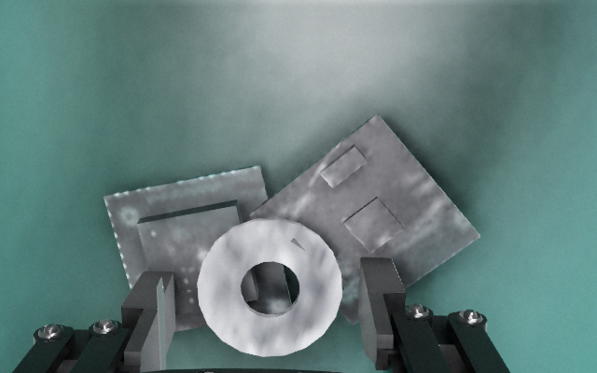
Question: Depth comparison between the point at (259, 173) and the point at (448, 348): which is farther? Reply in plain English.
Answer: Of the pair the point at (259, 173) and the point at (448, 348), the one farther out is the point at (259, 173).

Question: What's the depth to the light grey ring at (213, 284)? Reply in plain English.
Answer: The estimated depth of the light grey ring at (213, 284) from the camera is 16.5 centimeters.

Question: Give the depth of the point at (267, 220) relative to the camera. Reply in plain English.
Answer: Along the camera's viewing axis, the point at (267, 220) is 16.3 centimeters out.

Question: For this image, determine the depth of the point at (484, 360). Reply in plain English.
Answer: The range from the camera to the point at (484, 360) is 12.3 centimeters.

